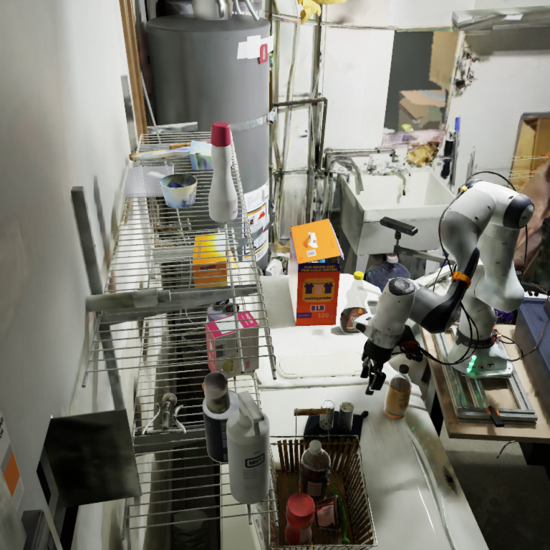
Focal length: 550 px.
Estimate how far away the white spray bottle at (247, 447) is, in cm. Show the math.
Physical size ≈ 7.8 cm
Edges: (227, 447), (269, 447)
Apparent size = 269 − 227 = 42 px
Depth = focal length × physical size / apparent size = 550 × 7.8 / 42 = 102.1 cm
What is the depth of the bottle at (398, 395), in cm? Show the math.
Physical size ≈ 6.9 cm
Edges: (386, 392), (409, 398)
Apparent size = √((409 − 386)² + (398 − 392)²) = 24 px
Depth = focal length × physical size / apparent size = 550 × 6.9 / 24 = 158.1 cm
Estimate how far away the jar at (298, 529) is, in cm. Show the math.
Physical size ≈ 6.2 cm
Edges: (285, 528), (311, 531)
Apparent size = √((311 − 285)² + (531 − 528)²) = 26 px
Depth = focal length × physical size / apparent size = 550 × 6.2 / 26 = 131.2 cm
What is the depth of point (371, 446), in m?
1.621
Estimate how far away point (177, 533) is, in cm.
160.9
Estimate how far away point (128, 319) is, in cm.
108.4
